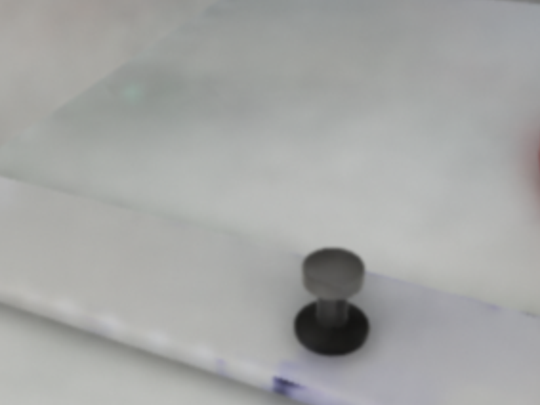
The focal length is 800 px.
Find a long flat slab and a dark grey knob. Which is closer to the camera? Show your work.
Long flat slab: pixel (159, 279), depth ≈ 23.1 cm
Dark grey knob: pixel (321, 333), depth ≈ 20.4 cm
Depths: 20.4 < 23.1
Answer: dark grey knob
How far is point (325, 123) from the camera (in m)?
0.334
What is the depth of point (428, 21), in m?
0.436
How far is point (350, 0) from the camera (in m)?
0.468
